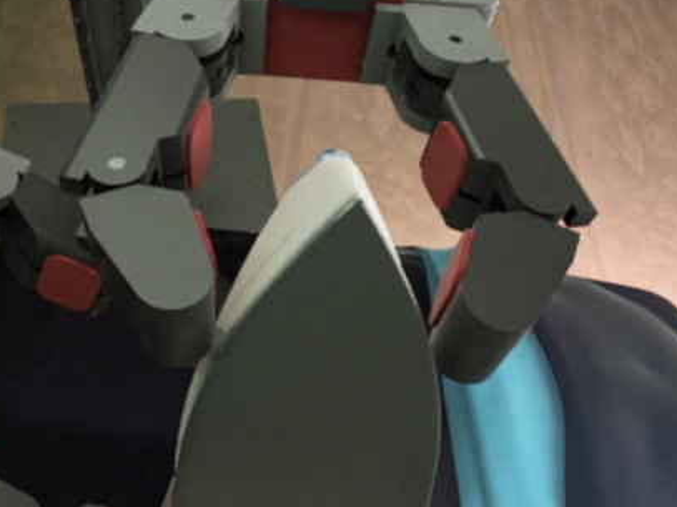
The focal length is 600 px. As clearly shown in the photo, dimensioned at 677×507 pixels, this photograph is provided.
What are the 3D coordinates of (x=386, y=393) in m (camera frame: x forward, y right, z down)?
(0.211, 0.016, 0.049)

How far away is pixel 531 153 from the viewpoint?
9.46 inches

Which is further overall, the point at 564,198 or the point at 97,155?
the point at 564,198

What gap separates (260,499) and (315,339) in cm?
9.3

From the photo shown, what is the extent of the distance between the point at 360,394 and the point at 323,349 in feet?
0.085

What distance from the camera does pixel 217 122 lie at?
1226mm

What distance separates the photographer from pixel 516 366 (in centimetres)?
37.7

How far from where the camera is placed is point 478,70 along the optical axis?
27.0 cm

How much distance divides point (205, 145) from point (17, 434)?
9.22 inches

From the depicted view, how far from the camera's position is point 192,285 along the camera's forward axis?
180 millimetres

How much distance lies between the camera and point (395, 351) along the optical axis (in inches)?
7.86

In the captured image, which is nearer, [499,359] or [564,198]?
[499,359]

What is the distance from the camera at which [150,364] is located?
0.390 m

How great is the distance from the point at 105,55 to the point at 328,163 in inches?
36.01

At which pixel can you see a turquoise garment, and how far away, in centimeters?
(491, 416), 35.1 centimeters

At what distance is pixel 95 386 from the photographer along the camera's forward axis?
374mm

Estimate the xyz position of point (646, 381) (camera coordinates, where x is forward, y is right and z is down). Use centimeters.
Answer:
(40.1, 19.3, 8.3)
